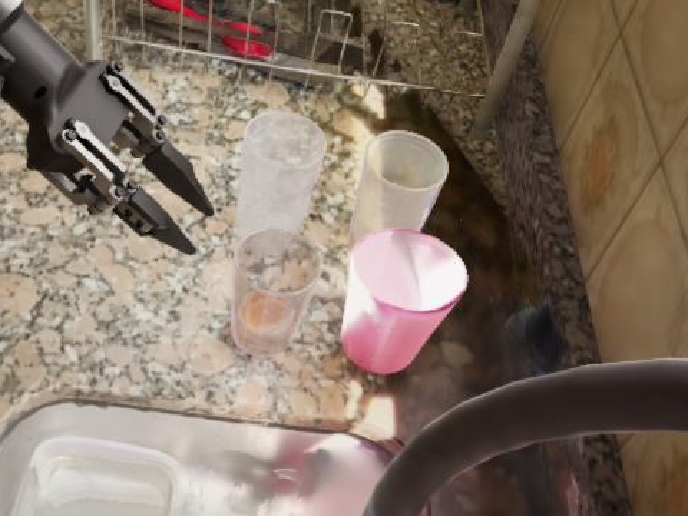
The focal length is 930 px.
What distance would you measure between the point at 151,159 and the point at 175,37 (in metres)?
0.37

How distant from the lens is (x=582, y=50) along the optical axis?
83.3 cm

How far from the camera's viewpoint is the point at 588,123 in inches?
31.35

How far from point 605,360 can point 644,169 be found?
143 mm

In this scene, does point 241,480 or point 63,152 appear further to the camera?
point 241,480

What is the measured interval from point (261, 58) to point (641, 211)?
442 mm

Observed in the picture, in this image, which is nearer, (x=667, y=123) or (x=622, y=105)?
(x=667, y=123)

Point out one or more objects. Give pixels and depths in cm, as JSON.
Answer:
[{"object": "frosted plastic cup", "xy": [278, 148], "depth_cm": 78.0}, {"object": "translucent cup", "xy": [396, 201], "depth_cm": 73.8}, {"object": "pink tumbler", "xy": [406, 297], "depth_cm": 76.0}]

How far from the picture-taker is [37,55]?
1.760ft

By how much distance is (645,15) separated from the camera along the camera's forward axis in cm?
71.4

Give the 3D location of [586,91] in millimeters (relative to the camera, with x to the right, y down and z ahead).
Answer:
(209, -144, 810)

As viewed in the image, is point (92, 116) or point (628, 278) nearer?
point (92, 116)

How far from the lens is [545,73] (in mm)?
924

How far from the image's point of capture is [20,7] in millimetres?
533

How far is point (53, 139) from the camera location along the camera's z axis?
0.54 meters

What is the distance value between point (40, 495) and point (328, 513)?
24.1cm

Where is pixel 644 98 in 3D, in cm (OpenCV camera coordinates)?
(22.2, -11.8, 69.6)

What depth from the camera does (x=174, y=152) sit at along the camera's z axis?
0.62m
